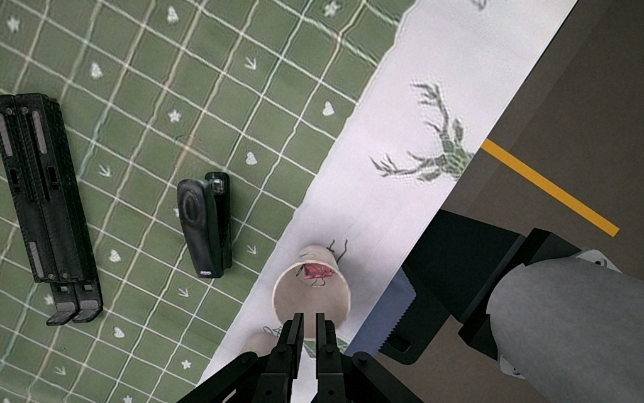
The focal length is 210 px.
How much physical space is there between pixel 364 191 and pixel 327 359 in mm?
179

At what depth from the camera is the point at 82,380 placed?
0.953ft

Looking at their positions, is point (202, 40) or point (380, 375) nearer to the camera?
point (380, 375)

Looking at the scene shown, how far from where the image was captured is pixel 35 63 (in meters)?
0.234

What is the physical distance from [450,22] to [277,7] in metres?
0.191

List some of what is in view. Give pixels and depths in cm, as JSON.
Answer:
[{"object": "pink binder clip", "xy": [320, 271], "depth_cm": 24.7}, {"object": "black folding stand", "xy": [46, 174], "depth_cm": 23.5}, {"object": "black stapler", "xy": [206, 195], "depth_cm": 20.3}]

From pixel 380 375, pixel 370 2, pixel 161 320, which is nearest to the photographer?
pixel 380 375

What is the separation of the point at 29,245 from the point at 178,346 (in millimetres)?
214

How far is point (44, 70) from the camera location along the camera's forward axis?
235 mm

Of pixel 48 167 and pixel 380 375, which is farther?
pixel 48 167

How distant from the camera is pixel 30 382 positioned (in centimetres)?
28.8

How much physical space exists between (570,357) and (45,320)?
60.0 centimetres

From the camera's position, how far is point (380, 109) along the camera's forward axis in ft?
0.786

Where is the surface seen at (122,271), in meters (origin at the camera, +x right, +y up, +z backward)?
(-0.259, -0.090, -0.268)

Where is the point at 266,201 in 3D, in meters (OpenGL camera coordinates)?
(-0.068, 0.000, -0.256)

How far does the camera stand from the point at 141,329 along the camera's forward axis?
27.9 cm

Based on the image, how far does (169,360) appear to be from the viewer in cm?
28.6

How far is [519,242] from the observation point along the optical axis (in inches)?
10.40
